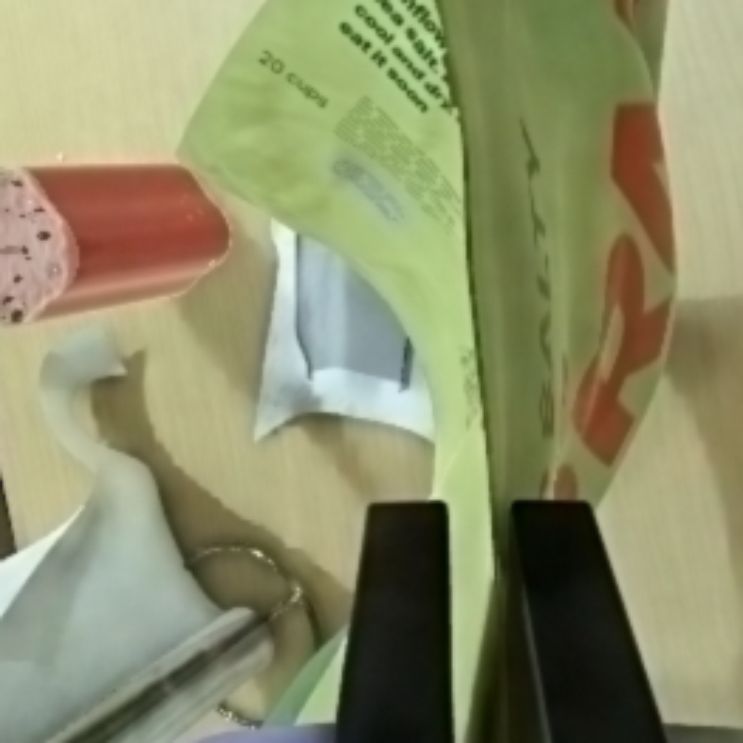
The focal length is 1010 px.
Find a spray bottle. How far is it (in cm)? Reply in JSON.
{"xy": [18, 266], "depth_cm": 49.5}
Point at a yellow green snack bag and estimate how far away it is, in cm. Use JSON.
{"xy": [425, 151], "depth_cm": 29.5}
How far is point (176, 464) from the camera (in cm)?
67.1
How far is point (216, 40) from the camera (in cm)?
61.4
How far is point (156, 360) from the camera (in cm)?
66.8
